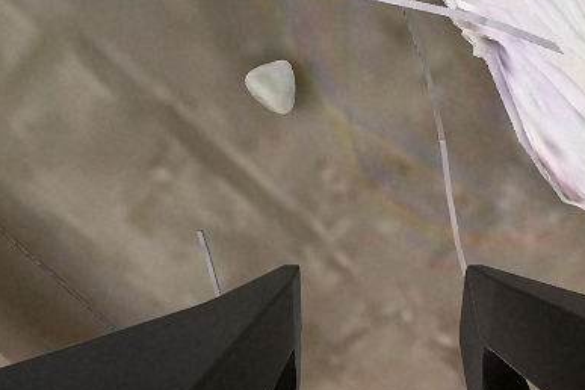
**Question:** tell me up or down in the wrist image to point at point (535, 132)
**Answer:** up

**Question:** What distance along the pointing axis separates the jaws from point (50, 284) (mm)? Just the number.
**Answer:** 32

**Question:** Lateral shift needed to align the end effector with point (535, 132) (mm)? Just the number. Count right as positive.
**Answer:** 24

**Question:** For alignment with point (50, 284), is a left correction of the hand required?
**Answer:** yes

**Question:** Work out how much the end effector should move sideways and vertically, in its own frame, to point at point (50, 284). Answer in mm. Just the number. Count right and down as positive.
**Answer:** (-70, 15)

